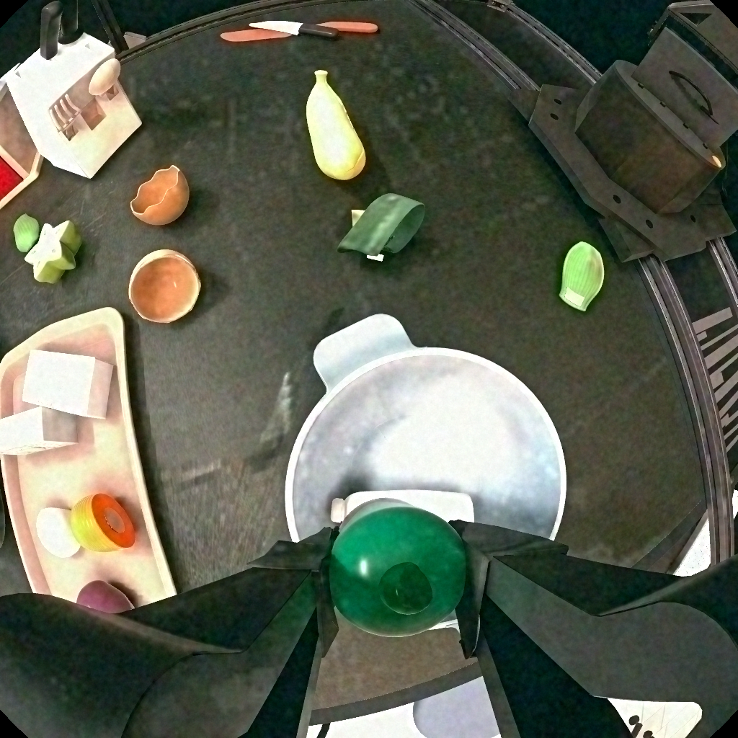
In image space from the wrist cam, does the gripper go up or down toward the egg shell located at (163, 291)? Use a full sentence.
Per the wrist feed, pointing the jaws at the egg shell located at (163, 291) needs a move up.
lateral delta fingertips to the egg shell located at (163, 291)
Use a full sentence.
In the left-right direction, the egg shell located at (163, 291) is displaced from the claw by 13.7 centimetres to the left.
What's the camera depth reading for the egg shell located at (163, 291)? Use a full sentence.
The egg shell located at (163, 291) has a depth from the camera of 19.0 centimetres.
